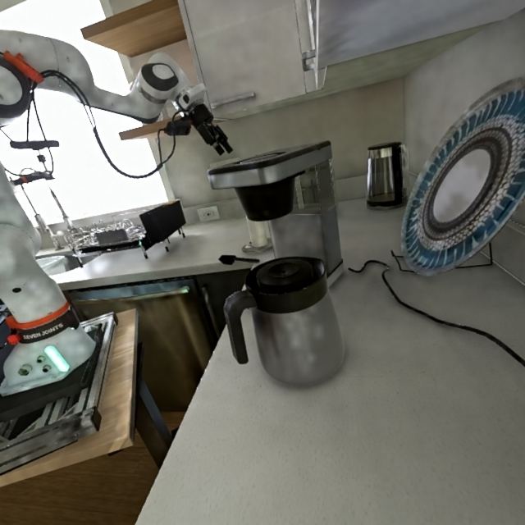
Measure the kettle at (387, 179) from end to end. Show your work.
Actual size ≈ 24.9 cm
Endpoints: (387, 142), (387, 205)
Size in pixels = 205 - 142 = 63 px
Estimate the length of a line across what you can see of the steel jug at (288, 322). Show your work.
Actual size ≈ 17.4 cm
Endpoints: (229, 337), (335, 311)
Size in pixels = √((335 - 229)² + (337 - 311)²) = 109 px
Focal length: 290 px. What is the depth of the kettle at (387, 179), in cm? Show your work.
Distance from the camera = focal length × actual size / size in pixels = 290 × 24.9 / 63 = 114.6 cm
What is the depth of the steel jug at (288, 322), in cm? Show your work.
Distance from the camera = focal length × actual size / size in pixels = 290 × 17.4 / 109 = 46.3 cm
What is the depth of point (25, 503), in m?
1.325
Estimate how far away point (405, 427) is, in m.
0.373
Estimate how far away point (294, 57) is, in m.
1.018
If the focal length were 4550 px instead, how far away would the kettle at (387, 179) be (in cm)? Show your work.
Distance from the camera = focal length × actual size / size in pixels = 4550 × 24.9 / 63 = 1798.3 cm
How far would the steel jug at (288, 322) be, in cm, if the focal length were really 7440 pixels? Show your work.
Distance from the camera = focal length × actual size / size in pixels = 7440 × 17.4 / 109 = 1187.7 cm
